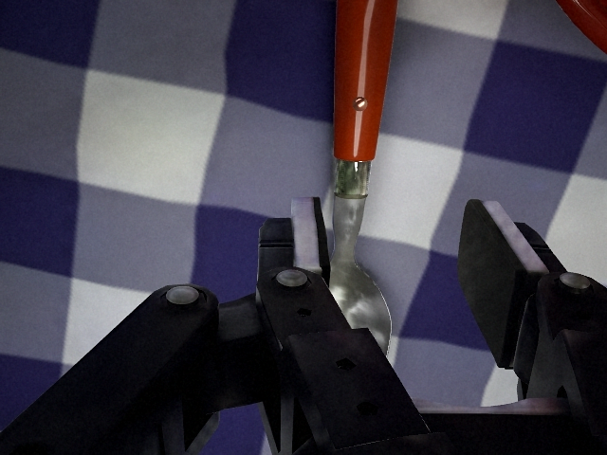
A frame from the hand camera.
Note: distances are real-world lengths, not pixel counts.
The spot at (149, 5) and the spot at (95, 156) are 5.7 cm apart.
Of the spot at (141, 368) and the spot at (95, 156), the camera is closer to the spot at (141, 368).
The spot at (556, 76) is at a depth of 24.7 cm.
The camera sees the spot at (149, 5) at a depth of 23.2 cm.
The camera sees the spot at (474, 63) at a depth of 24.4 cm.
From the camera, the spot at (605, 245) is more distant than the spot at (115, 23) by 4.2 cm.
